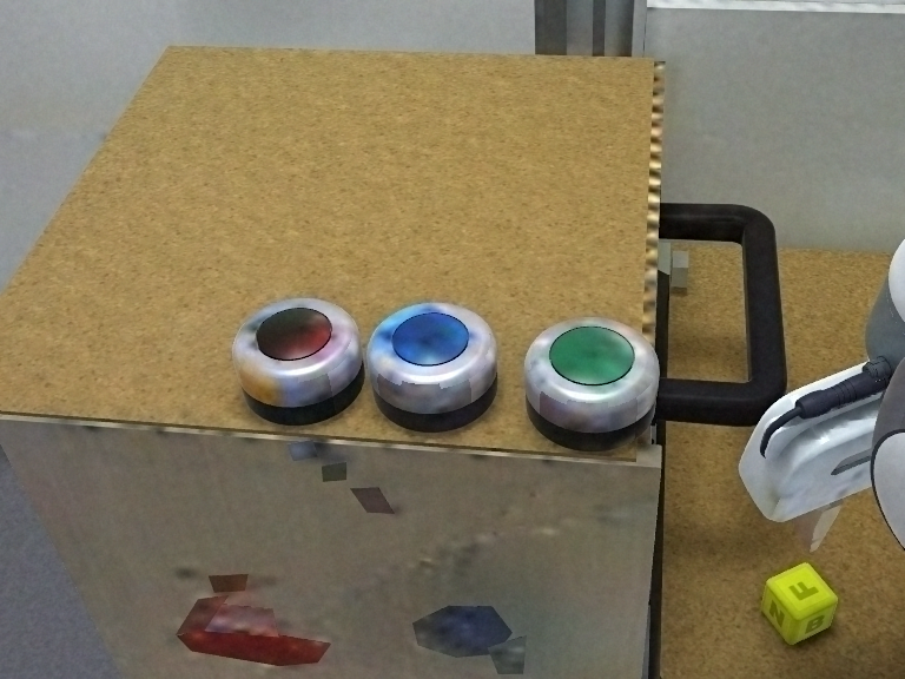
proximity winner the black handle at (763,307) vs the blue-topped push button at (427,394):
blue-topped push button
the green-topped push button at (572,410) breadth (metres):
0.069
the yellow block at (808,610)_width (metres):
0.044
